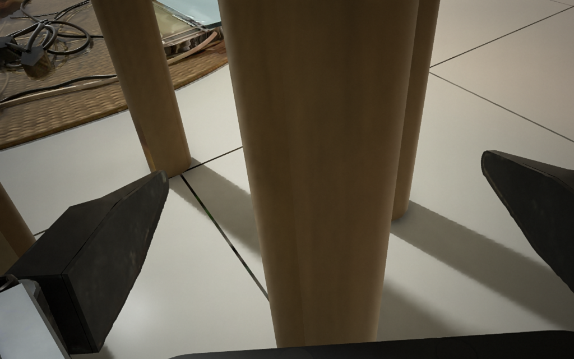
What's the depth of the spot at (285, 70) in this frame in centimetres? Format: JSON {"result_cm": 10.1}
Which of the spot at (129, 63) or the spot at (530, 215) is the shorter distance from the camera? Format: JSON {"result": "spot at (530, 215)"}
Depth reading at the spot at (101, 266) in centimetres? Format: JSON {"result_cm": 8.5}
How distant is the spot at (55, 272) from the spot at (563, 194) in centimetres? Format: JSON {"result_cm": 10.5}
